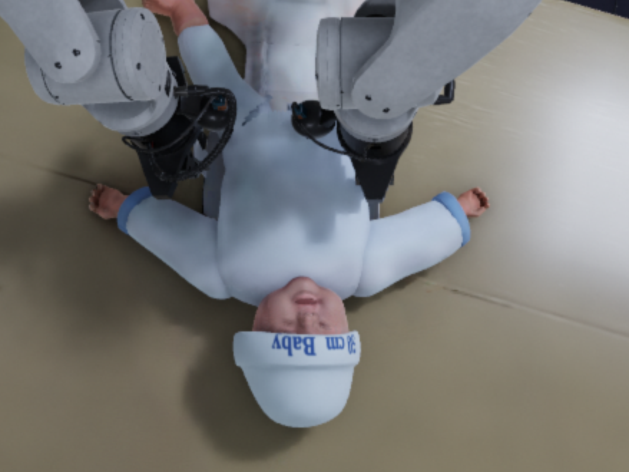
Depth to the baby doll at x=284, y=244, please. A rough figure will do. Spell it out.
thirty-six inches
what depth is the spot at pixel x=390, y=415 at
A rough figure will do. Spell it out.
thirty-nine inches
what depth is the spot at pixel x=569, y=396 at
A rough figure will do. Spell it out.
forty inches
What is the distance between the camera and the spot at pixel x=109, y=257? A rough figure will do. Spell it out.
forty inches
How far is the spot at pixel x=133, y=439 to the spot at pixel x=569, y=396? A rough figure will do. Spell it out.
nineteen inches
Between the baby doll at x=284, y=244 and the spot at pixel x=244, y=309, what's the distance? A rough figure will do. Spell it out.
five inches
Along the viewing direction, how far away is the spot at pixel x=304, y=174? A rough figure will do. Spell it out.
thirty-seven inches
